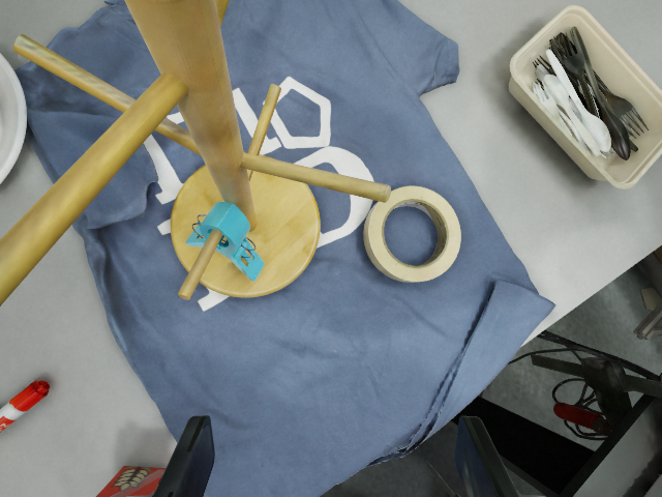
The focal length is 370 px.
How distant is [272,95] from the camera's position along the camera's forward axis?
0.28 meters

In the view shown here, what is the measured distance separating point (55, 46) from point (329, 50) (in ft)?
1.02

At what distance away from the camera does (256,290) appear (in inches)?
16.07

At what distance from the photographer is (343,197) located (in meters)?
0.45

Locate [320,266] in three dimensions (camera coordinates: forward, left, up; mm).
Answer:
(432, 13, -21)

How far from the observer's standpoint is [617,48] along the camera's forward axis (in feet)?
1.60

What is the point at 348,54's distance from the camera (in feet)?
1.56

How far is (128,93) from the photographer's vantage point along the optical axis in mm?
427

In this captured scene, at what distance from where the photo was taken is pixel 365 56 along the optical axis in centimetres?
48.0

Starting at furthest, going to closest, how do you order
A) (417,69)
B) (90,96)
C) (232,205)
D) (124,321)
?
(417,69) → (90,96) → (124,321) → (232,205)

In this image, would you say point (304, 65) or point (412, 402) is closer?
point (412, 402)

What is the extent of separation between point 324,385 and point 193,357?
145 mm

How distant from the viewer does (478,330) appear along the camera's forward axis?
1.466 feet

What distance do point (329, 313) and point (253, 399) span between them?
0.405ft

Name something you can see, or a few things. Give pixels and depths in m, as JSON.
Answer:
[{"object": "white plastic spoon", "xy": [596, 134], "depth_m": 0.495}, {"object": "beige tray", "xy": [627, 176], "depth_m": 0.476}, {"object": "black plastic spoon", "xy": [618, 126], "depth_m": 0.493}, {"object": "black plastic fork", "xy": [578, 66], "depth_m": 0.497}, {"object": "wooden holder", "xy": [272, 201], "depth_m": 0.423}, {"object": "black cutlery", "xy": [621, 107], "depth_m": 0.515}]

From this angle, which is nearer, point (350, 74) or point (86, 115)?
point (86, 115)

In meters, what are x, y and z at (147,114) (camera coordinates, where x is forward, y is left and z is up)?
(0.111, 0.055, 0.040)

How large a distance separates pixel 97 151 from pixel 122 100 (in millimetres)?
107
